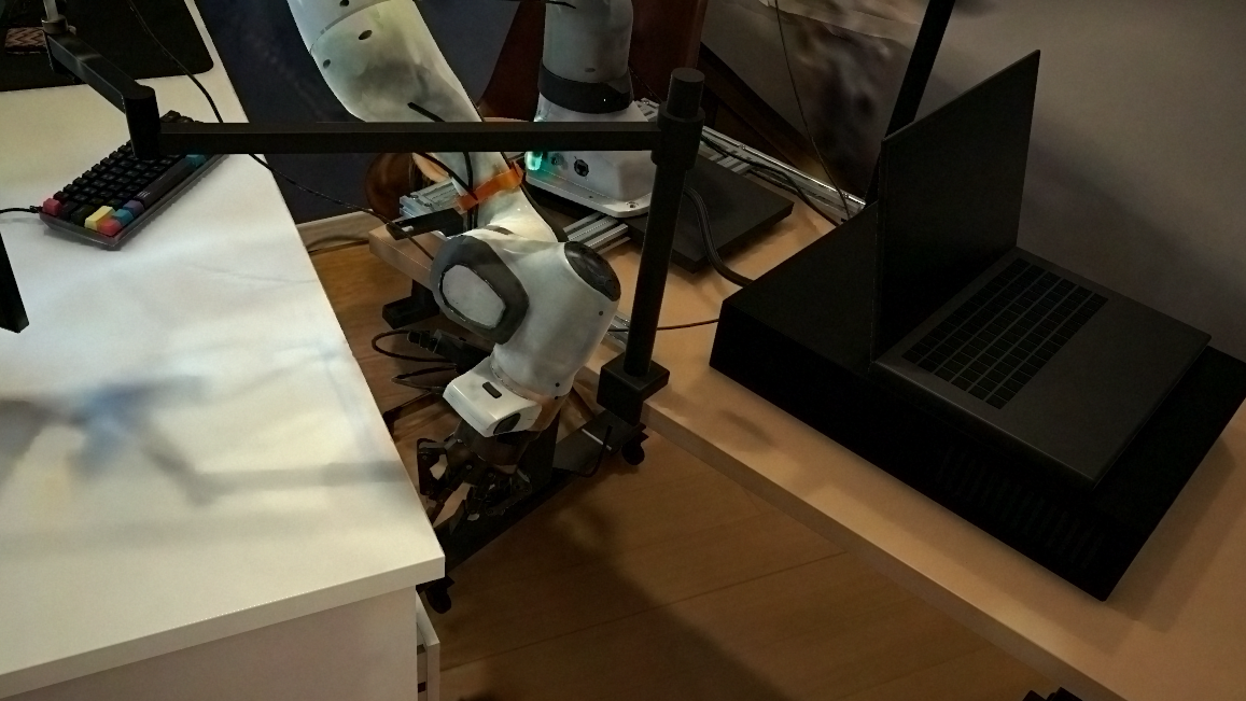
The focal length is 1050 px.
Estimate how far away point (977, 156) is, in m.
1.102
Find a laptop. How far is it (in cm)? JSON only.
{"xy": [999, 350], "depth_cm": 110.0}
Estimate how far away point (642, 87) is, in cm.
201.3
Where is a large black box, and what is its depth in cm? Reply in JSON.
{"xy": [783, 316], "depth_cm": 114.5}
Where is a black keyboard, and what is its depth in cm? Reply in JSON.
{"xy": [129, 200], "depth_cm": 132.8}
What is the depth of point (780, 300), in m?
1.165
